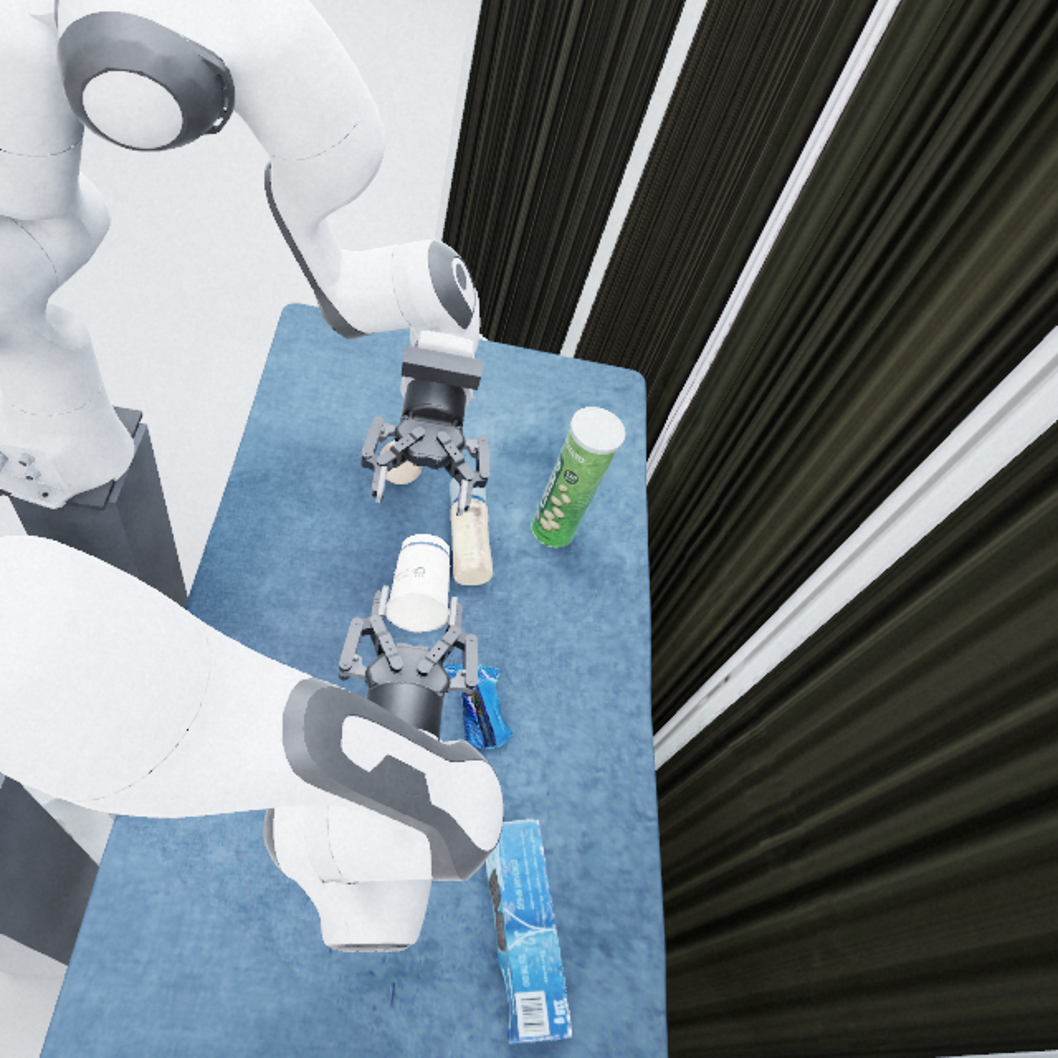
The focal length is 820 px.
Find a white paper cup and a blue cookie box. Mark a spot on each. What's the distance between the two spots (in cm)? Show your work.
White paper cup: at (432, 554), depth ≈ 87.2 cm
Blue cookie box: at (524, 918), depth ≈ 87.5 cm
Difference in the image plane ≈ 40.2 cm
Depth difference = 87.5 - 87.2 = 0.3 cm
Total distance = sqrt(difference in the image plane^2 + depth difference^2) = sqrt(40.2^2 + 0.3^2) = 40.2 cm
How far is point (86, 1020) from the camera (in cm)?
78.5
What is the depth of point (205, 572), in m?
1.064
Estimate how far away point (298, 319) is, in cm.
134.5
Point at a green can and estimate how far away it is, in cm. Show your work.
Position in the image: (567, 511)
Opposite edges: (547, 483), (590, 503)
Size in pixels = sqrt((590 - 547)^2 + (503 - 483)^2) = 47 px
Physical size ≈ 6.5 cm
Distance = focal length * physical size / size in pixels = 820 * 6.5 / 47 = 113.4 cm
